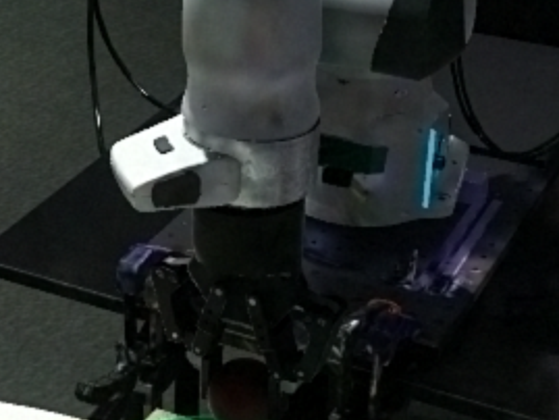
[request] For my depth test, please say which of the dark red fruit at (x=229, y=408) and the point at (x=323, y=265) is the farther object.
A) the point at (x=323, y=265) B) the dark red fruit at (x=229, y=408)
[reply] A)
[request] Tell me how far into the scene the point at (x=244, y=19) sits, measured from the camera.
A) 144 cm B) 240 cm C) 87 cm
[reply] C)
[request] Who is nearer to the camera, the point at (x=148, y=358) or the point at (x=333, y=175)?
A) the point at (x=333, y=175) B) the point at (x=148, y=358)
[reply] A)
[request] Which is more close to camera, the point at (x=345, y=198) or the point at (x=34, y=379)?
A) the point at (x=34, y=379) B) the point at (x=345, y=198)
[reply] B)
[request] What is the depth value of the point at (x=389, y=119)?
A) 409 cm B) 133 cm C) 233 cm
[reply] B)
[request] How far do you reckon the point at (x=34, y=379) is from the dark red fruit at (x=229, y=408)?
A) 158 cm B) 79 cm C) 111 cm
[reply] A)
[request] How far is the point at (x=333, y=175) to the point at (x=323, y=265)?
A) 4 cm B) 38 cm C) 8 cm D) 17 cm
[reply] B)
